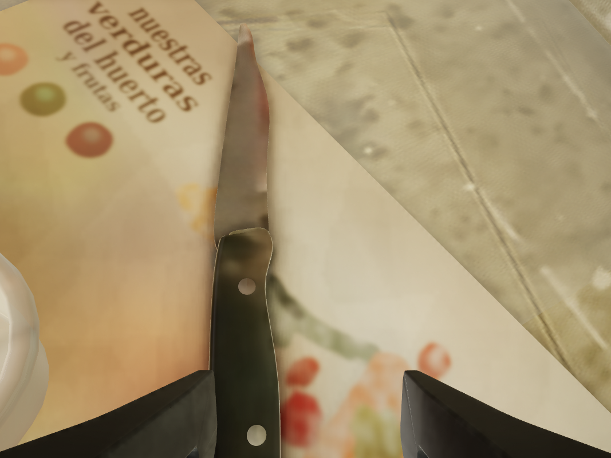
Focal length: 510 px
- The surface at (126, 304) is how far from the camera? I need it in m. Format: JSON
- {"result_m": 0.166}
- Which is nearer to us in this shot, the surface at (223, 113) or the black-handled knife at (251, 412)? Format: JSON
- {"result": "black-handled knife at (251, 412)"}
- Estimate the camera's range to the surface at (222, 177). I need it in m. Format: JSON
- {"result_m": 0.186}
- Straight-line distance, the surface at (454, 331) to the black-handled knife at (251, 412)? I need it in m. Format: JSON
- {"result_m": 0.079}
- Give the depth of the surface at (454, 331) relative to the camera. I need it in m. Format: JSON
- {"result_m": 0.181}
